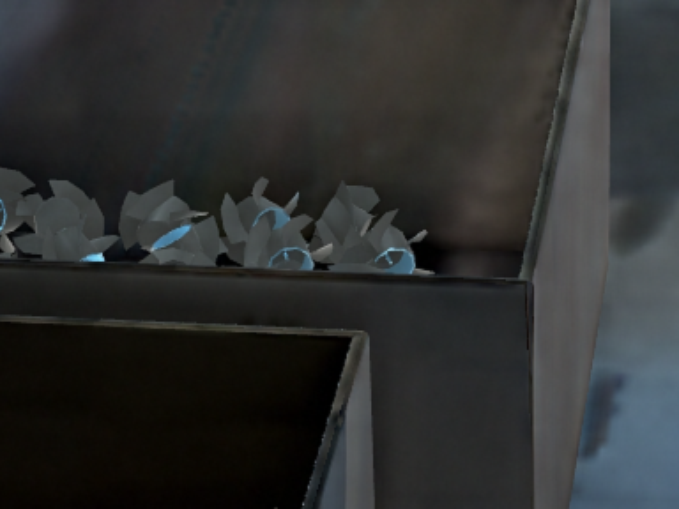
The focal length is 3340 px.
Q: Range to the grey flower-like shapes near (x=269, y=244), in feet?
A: 5.2
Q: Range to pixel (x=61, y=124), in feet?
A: 5.4
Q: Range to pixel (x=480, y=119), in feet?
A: 5.3
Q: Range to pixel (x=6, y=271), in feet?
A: 4.1
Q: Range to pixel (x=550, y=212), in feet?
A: 4.2
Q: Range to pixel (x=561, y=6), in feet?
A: 5.2
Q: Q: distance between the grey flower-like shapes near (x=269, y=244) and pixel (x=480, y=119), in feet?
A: 0.4
